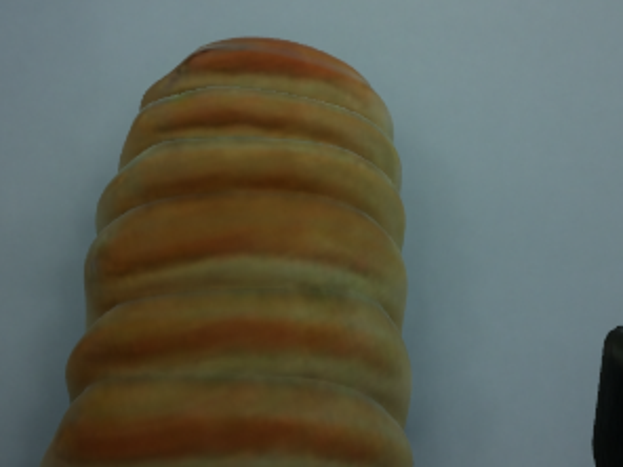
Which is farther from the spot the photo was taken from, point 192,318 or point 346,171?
Point 346,171 lies farther out.
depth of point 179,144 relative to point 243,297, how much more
by 23 millimetres
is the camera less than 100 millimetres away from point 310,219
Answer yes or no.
no
